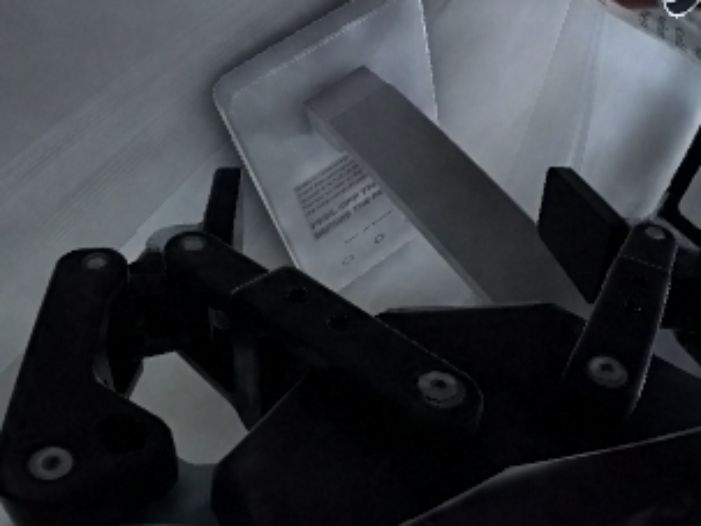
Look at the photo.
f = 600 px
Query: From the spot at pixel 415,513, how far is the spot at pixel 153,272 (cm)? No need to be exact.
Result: 7cm
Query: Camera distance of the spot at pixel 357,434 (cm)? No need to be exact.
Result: 8cm
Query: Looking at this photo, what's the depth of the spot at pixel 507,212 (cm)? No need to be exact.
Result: 22cm
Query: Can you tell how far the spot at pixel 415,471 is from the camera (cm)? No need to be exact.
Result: 7cm
